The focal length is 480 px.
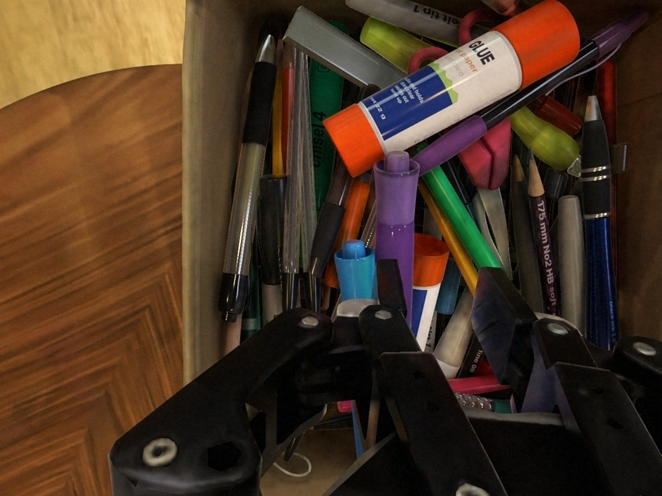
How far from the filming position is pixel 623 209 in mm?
230

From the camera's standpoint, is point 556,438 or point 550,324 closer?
point 556,438

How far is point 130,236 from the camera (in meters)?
0.284

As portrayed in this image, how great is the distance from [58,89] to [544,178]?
0.886 ft

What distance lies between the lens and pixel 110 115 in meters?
0.274

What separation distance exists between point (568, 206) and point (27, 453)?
0.349 meters

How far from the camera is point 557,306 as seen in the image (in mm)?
235

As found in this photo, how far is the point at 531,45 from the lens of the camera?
0.185 meters

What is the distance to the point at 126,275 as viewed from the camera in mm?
287

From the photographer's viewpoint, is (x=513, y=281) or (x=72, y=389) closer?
(x=513, y=281)

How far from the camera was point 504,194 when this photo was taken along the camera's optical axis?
254mm

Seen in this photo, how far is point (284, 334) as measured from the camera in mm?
108

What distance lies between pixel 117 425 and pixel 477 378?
0.222 metres

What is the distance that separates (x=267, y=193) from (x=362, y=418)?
0.123 metres

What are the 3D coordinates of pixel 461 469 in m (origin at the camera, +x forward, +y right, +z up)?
(0.070, 0.019, -0.033)

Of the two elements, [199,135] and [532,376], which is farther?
[199,135]

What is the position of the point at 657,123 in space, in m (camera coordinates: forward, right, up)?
(0.212, 0.145, 0.055)
